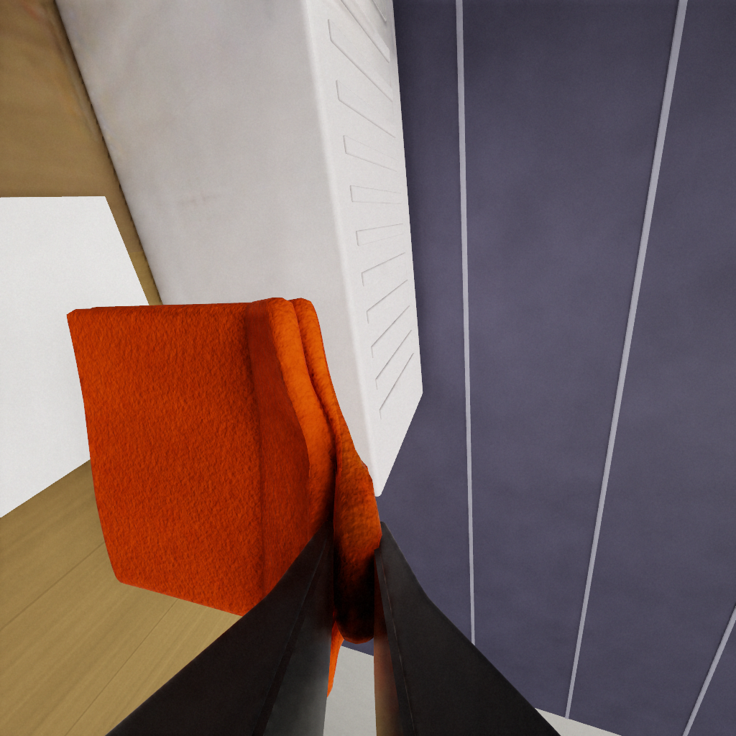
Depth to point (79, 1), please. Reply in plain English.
By my estimate, point (79, 1) is 0.147 m from the camera.
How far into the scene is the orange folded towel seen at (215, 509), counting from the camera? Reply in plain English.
By my estimate, the orange folded towel seen at (215, 509) is 0.111 m from the camera.
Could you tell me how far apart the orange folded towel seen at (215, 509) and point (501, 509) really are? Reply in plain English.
The estimated distance from point (501, 509) to the orange folded towel seen at (215, 509) is 0.338 m.
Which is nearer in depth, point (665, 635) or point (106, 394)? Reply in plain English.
In the depth comparison of point (665, 635) and point (106, 394), the closer one is point (106, 394).
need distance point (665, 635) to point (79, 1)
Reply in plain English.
The direct distance between point (665, 635) and point (79, 1) works out to 0.655 m.
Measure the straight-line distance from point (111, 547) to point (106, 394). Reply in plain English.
Point (106, 394) lies at a distance from point (111, 547) of about 0.059 m.
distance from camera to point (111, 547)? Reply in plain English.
Point (111, 547) sits 0.129 m from the camera.
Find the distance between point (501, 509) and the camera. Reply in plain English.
The scene depth at point (501, 509) is 0.368 m.
